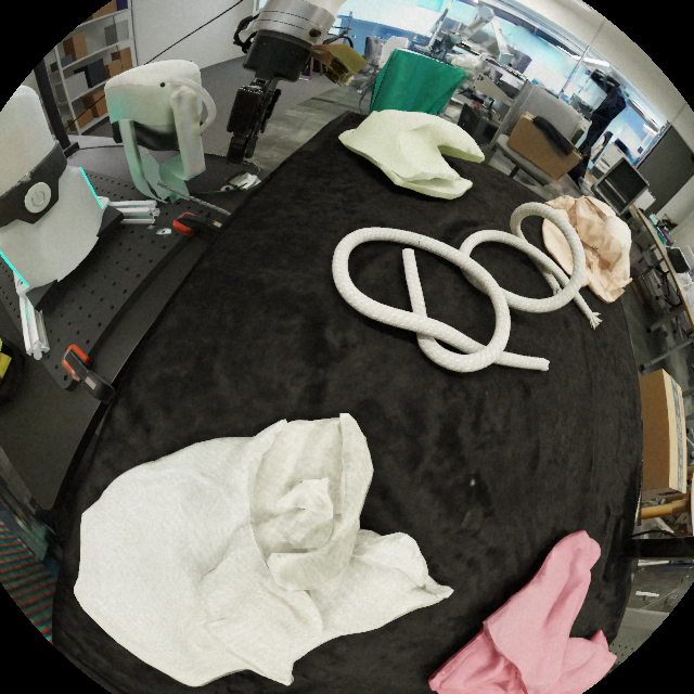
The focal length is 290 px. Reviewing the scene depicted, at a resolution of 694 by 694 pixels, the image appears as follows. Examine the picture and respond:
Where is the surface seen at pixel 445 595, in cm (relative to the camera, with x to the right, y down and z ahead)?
(6.5, 16.4, 13.3)

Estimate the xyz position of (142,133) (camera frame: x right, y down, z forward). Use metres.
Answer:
(-0.242, -0.253, 0.214)

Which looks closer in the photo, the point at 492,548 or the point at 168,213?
the point at 492,548

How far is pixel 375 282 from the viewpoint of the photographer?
24.4 cm

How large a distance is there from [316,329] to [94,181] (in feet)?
1.871

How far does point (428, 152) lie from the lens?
0.970 ft

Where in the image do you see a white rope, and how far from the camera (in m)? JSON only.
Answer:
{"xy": [377, 311], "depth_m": 0.204}

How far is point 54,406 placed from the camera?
8.29 inches

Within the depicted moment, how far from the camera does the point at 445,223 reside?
29.7 cm

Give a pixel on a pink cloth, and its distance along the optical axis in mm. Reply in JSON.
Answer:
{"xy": [537, 607], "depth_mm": 118}

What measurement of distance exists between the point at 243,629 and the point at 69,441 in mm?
284

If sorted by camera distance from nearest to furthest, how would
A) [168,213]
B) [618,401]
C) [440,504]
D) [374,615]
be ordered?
1. [374,615]
2. [440,504]
3. [618,401]
4. [168,213]

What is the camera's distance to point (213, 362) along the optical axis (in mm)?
190

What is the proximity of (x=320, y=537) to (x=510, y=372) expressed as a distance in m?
0.210

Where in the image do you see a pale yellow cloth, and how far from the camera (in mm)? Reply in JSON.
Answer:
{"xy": [409, 156], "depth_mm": 278}

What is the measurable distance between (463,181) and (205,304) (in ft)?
1.172

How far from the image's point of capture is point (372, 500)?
17.1 centimetres

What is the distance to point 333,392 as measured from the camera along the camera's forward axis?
0.197m

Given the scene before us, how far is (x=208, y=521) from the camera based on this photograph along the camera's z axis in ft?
0.398

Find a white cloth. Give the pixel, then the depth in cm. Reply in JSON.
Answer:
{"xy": [207, 580], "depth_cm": 9.8}

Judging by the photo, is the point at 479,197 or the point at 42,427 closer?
the point at 42,427
